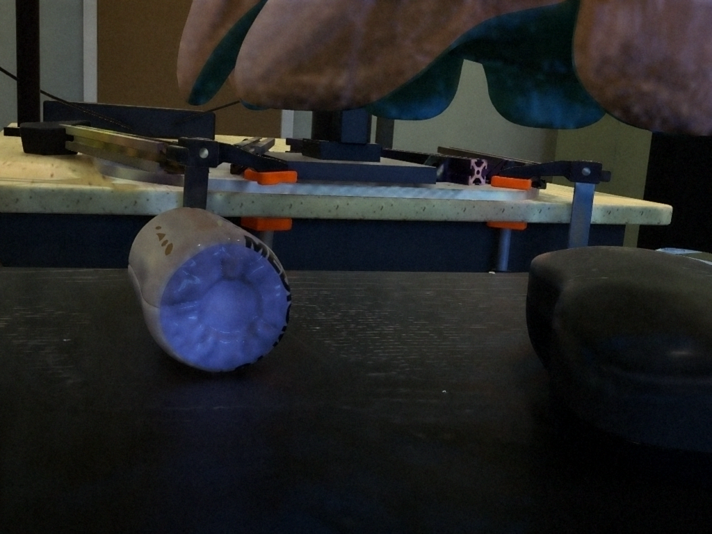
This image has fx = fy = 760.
- From the camera, how far is the spot at (617, 407), in mm?
- Its depth is about 179 mm.
- Range to the cylinder located at (201, 311), in mm?
- Roughly 258 mm from the viewpoint.
- Which one's further back, the spot at (185, 448) or the spot at (438, 222)?
- The spot at (438, 222) lies farther out.
- Is the spot at (694, 380) at a shallower depth than the spot at (117, 205)? Write 1 for yes and 0 for no.
- 1
